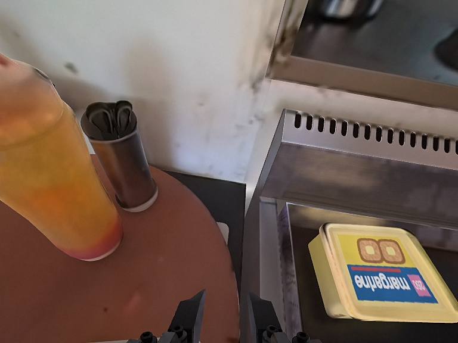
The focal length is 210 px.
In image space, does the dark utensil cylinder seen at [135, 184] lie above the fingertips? yes
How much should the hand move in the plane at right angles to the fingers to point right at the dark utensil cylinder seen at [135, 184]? 148 millimeters to the left, 97 millimeters up
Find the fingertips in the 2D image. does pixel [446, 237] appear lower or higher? higher
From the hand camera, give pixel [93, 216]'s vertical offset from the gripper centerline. 54 millimeters up
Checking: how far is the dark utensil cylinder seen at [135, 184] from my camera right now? 327 millimeters
